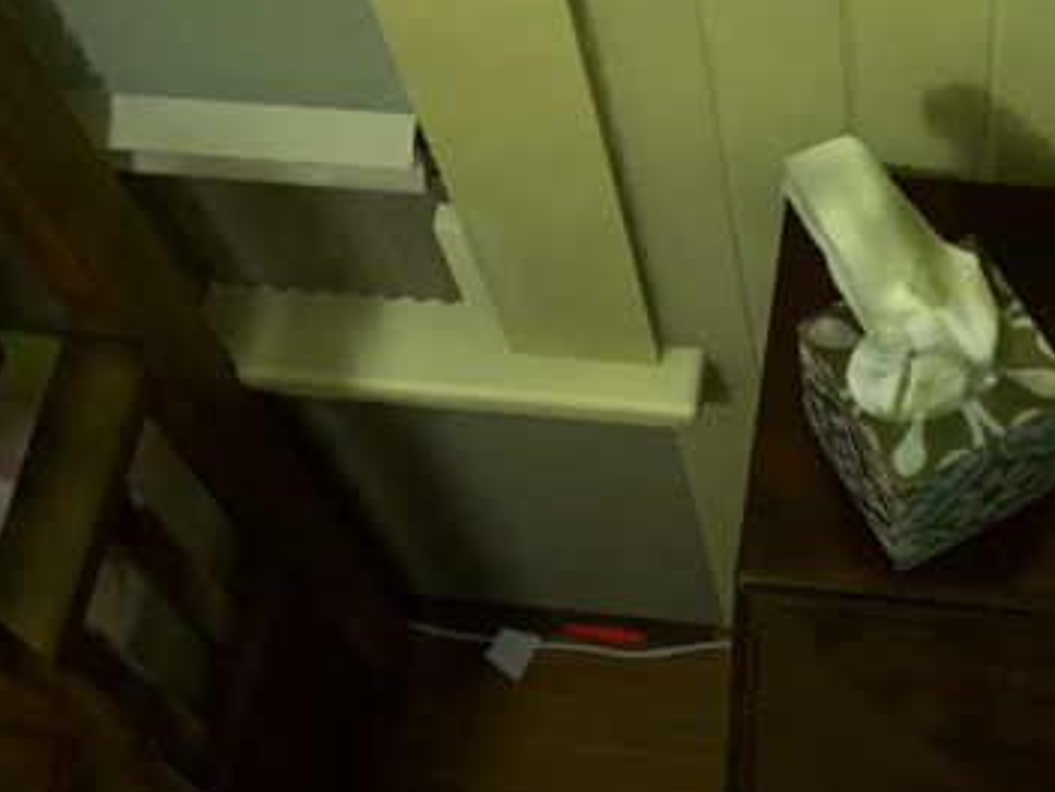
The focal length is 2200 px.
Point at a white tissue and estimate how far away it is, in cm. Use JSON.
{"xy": [864, 235], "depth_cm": 113.7}
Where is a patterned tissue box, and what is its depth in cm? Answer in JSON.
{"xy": [951, 454], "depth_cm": 114.8}
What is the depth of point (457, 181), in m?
1.46
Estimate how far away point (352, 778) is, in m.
2.25
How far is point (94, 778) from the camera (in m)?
1.42
